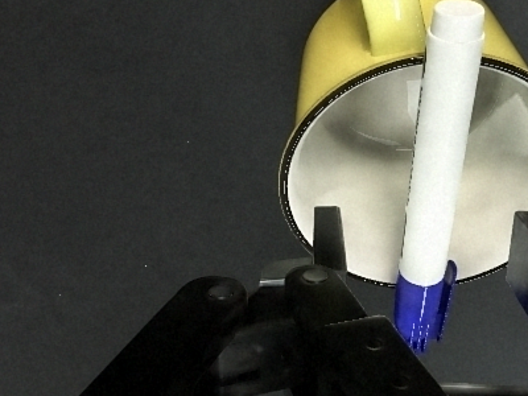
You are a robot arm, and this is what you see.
The white marker at pixel 434,198 appears at a camera distance of 18.1 cm.
For the fingers to point right at pixel 56,17, the wrist-cam view says move up.
The end effector points straight at the white marker at pixel 434,198 after shifting 0.6 cm to the right and 0.6 cm up.
In the pointing direction, the distance still to close between the jaws and pixel 56,17 is 10.7 cm.
For alignment with pixel 56,17, the direction of travel is left.
